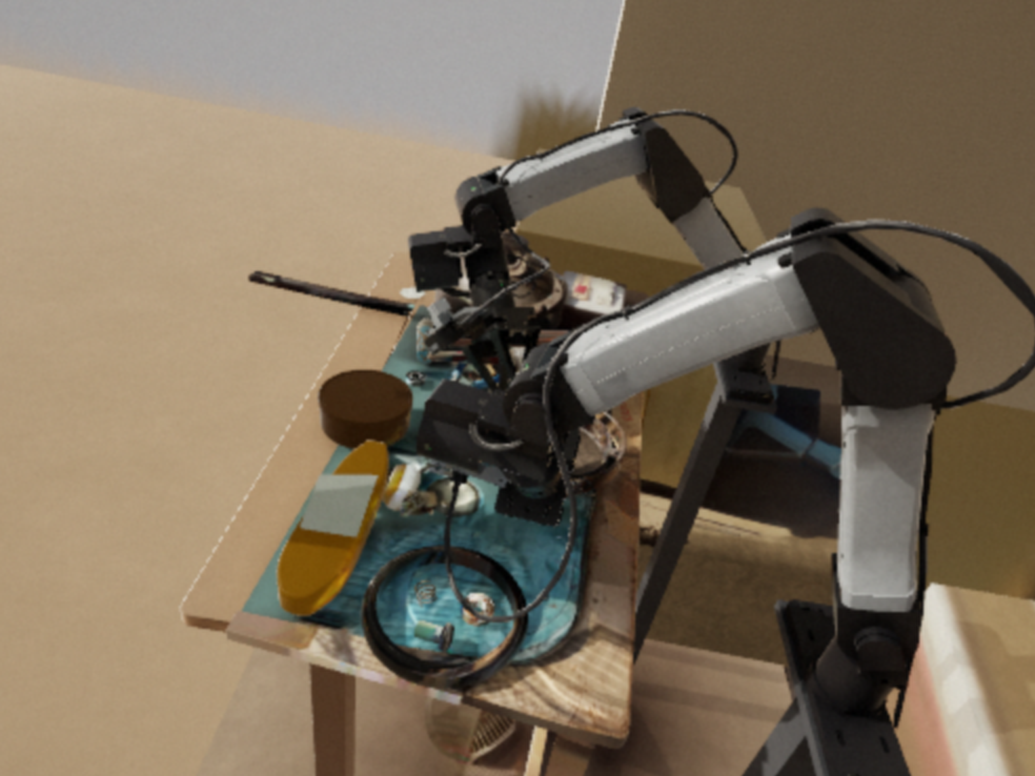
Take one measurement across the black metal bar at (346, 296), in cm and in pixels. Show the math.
Physical size: about 27.6 cm
Edges: (248, 276), (411, 310)
Apparent size = sqrt((411 - 248)^2 + (310 - 276)^2) = 167 px
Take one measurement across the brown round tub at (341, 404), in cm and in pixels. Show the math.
Physical size: about 10.9 cm
Edges: (319, 410), (411, 410)
Apparent size = 411 - 319 = 92 px
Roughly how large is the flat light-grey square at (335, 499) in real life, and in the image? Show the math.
Physical size: about 5.9 cm
Edges: (313, 492), (365, 510)
Apparent size = sqrt((365 - 313)^2 + (510 - 492)^2) = 55 px
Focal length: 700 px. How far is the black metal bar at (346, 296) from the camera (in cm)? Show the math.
Distance from the camera = focal length * physical size / apparent size = 700 * 27.6 / 167 = 115.7 cm
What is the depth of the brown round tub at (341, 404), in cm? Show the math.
Distance from the camera = focal length * physical size / apparent size = 700 * 10.9 / 92 = 82.9 cm
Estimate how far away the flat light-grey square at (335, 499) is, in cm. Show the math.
Distance from the camera = focal length * physical size / apparent size = 700 * 5.9 / 55 = 75.1 cm
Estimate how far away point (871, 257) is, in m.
0.48
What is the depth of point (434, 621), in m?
0.68
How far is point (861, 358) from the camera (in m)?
0.44
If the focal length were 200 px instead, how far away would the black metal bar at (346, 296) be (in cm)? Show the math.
Distance from the camera = focal length * physical size / apparent size = 200 * 27.6 / 167 = 33.1 cm
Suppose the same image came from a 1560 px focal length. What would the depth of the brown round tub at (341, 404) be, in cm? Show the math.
Distance from the camera = focal length * physical size / apparent size = 1560 * 10.9 / 92 = 184.8 cm
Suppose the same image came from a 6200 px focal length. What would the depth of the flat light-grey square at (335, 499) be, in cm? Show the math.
Distance from the camera = focal length * physical size / apparent size = 6200 * 5.9 / 55 = 665.1 cm
